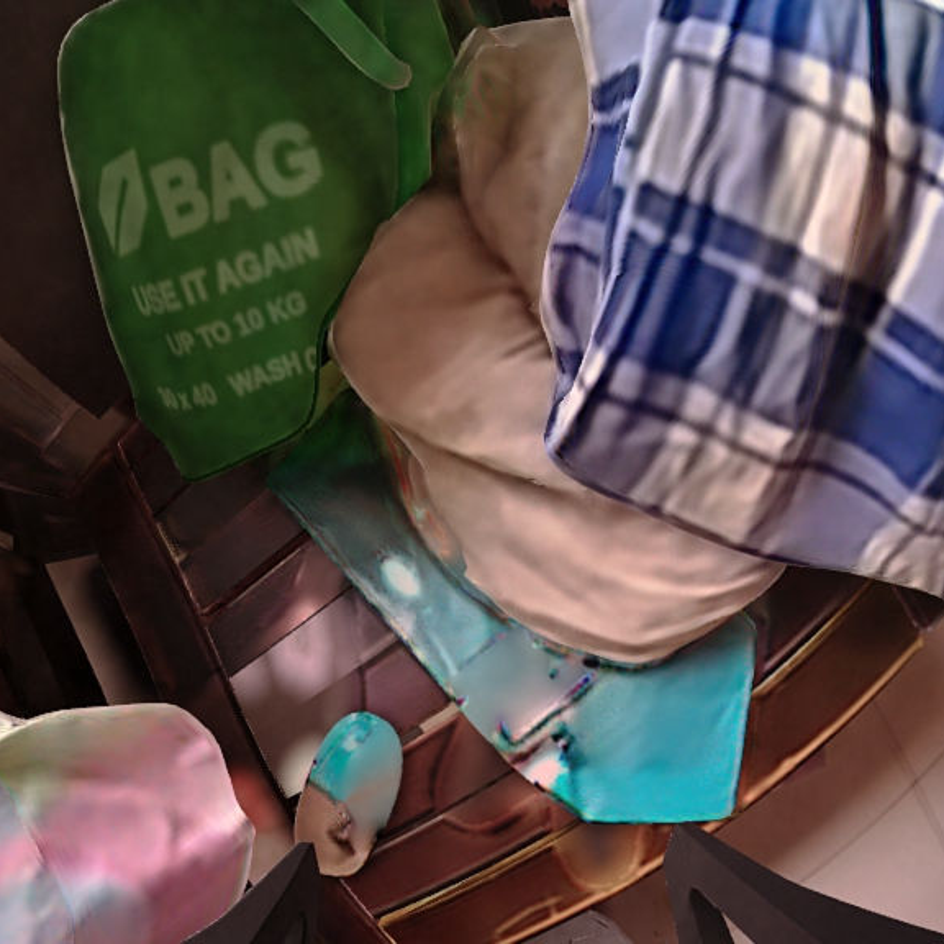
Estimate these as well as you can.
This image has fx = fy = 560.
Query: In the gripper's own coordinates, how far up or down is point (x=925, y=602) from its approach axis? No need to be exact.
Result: down by 0.04 meters
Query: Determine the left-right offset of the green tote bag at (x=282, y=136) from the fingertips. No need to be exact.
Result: left by 0.10 meters
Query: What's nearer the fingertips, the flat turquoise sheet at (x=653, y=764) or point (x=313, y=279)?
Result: the flat turquoise sheet at (x=653, y=764)
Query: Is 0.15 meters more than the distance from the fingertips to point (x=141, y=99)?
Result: nope
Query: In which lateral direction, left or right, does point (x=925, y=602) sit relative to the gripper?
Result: right
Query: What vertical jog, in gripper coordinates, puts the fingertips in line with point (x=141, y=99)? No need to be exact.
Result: up by 0.25 meters
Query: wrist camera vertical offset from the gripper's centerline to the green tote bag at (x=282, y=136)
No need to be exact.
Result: up by 0.23 meters
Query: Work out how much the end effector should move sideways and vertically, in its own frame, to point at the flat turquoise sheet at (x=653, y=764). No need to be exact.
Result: right by 0.11 meters, down by 0.13 meters
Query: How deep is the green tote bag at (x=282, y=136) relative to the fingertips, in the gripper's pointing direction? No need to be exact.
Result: 0.21 meters
